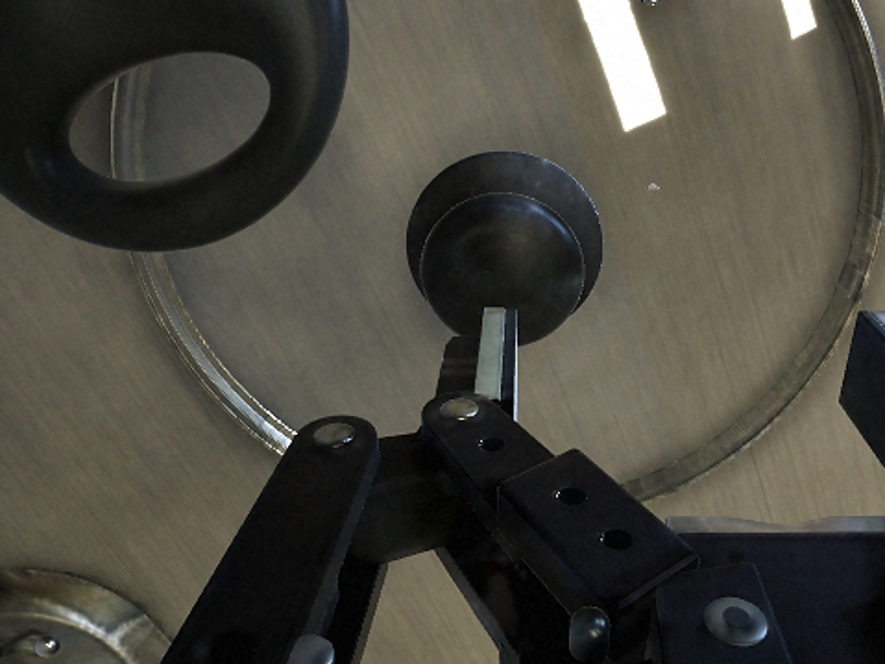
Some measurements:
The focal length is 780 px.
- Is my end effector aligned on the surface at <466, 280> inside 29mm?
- no
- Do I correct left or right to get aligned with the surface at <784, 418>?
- right
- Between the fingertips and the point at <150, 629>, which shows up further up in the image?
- the fingertips
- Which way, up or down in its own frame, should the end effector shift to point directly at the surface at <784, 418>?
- down
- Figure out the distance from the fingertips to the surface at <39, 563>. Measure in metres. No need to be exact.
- 0.30m
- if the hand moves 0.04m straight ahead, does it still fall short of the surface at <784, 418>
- yes
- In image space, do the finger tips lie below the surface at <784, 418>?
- no
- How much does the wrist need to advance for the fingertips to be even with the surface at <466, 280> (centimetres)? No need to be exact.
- 4cm
